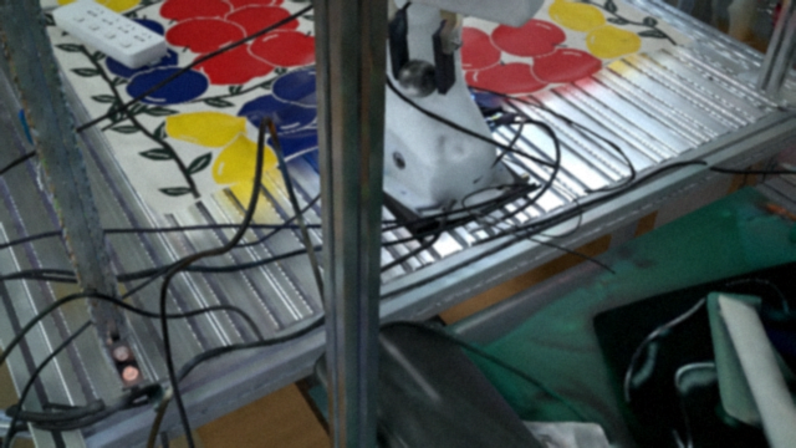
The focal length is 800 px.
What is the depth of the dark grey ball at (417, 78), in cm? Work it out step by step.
Real size ≈ 3.0 cm
Opposite edges: (417, 59), (417, 96)
Size in pixels = 96 - 59 = 37 px
Depth = focal length * real size / size in pixels = 800 * 3.0 / 37 = 64.9 cm
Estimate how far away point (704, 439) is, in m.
0.783
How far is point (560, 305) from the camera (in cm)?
92.9
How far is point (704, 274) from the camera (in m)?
0.973
